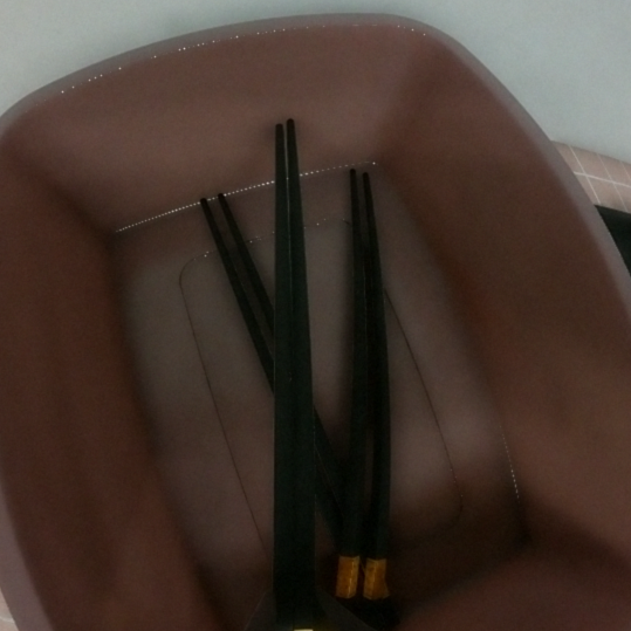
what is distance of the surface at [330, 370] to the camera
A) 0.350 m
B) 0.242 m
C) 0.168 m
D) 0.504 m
C
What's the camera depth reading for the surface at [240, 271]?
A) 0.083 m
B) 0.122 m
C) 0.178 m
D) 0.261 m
C
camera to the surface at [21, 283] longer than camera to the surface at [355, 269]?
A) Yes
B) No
B
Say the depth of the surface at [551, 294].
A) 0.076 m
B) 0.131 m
B
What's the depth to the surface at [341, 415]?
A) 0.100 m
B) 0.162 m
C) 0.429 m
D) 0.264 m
B
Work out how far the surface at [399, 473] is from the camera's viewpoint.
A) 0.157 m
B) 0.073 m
A
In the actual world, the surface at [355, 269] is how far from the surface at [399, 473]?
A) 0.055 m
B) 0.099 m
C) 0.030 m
B
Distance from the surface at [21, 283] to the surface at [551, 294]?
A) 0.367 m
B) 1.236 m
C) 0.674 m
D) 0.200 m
D
